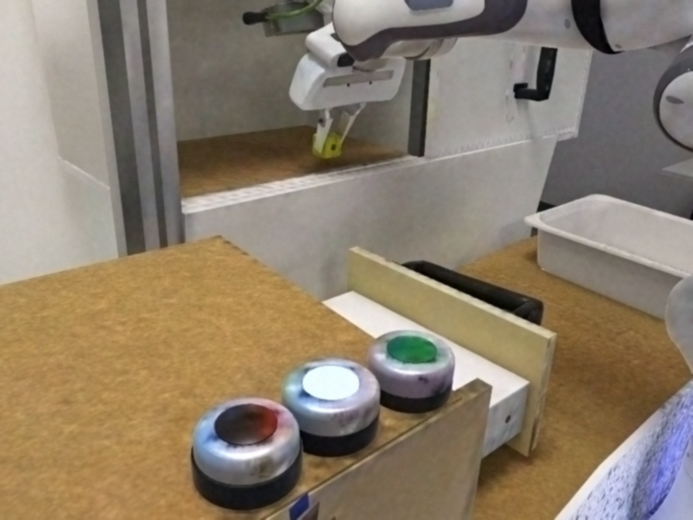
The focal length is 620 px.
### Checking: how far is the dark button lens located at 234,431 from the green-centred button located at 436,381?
Around 0.161 m, point to point.

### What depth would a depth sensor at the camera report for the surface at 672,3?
Roughly 0.539 m from the viewpoint.

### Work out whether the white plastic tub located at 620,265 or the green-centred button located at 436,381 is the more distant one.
The white plastic tub is further.

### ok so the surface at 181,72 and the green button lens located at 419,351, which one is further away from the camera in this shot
Probably the surface at 181,72.

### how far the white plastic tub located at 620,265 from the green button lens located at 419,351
0.773 m

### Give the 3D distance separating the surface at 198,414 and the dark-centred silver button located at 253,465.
My estimate is 0.106 m.

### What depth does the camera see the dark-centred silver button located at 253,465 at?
About 0.373 m.

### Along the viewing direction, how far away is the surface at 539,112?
Approximately 1.276 m.

